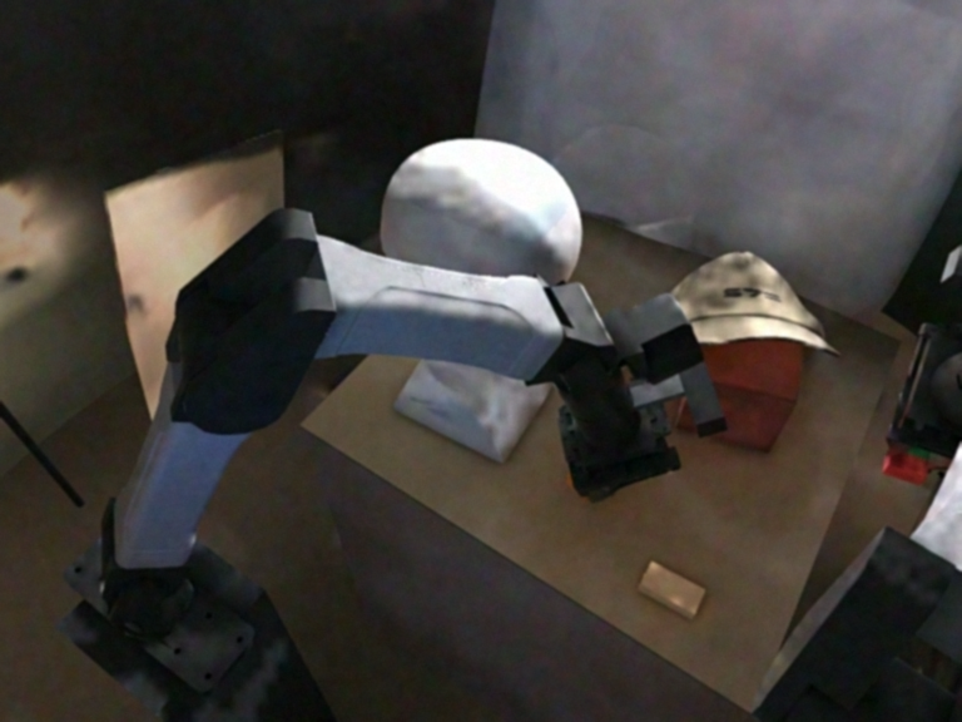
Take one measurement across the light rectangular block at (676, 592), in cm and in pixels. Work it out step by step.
True size ≈ 5.8 cm
Endpoints: (644, 575), (700, 605)
Apparent size = sqrt((700 - 644)^2 + (605 - 575)^2) = 64 px
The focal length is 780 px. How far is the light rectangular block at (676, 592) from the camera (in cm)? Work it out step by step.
Distance = focal length * true size / apparent size = 780 * 5.8 / 64 = 70.7 cm
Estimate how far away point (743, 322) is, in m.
0.82
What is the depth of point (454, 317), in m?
0.52
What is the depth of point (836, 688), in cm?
33.6
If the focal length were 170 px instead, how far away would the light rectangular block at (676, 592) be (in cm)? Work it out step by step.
Distance = focal length * true size / apparent size = 170 * 5.8 / 64 = 15.4 cm
